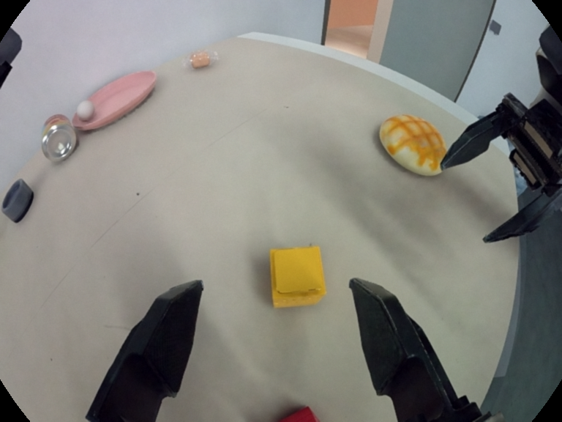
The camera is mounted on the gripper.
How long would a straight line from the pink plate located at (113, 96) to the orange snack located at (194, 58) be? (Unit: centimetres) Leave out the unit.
19.9
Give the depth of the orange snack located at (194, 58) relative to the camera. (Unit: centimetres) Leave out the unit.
36.9
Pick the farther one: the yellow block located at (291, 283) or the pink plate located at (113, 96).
pink plate
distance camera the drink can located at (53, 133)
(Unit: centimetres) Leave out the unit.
20.7
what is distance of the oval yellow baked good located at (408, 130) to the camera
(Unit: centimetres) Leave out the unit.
21.9
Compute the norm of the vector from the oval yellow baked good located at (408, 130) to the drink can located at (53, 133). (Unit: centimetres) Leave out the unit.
50.3
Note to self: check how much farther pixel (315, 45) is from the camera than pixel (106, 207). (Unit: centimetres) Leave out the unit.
28.2
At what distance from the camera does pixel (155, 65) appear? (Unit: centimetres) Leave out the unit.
42.7
